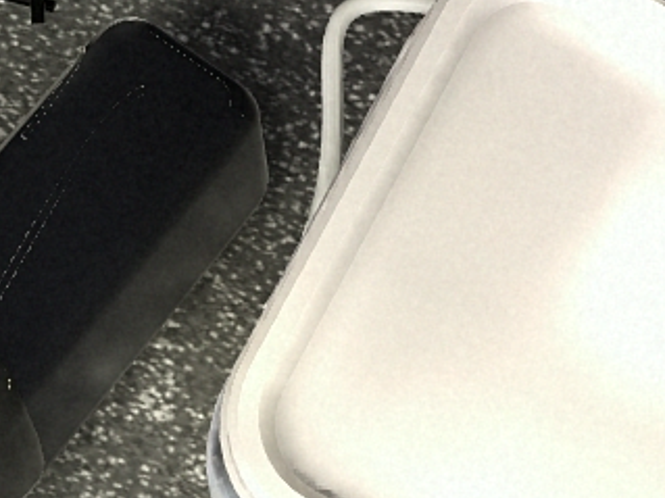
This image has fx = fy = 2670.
What's the depth of the black electric pencil sharpener at <146, 228> in this frame? -> Looks like 943 mm.
Work out how far point <349, 76> is from the camera's viewpoint. -> Approximately 1067 mm.
Report the depth value at point <76, 486>. -> Approximately 1013 mm.
